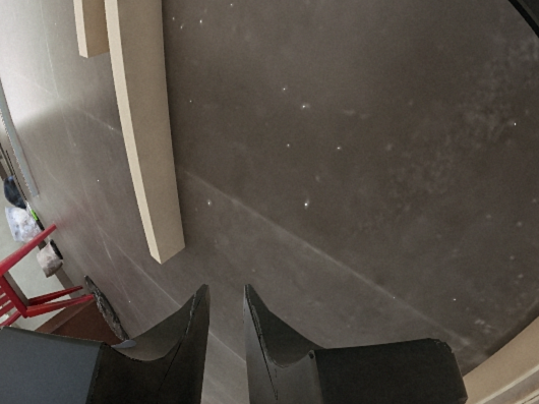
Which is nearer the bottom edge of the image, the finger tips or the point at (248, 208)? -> the finger tips
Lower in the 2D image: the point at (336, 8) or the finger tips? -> the finger tips
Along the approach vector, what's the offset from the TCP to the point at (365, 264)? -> 1.5 inches
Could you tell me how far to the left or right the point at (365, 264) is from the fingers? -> 3.4 inches to the right
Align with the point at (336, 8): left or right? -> right
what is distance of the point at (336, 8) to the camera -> 4.9 inches
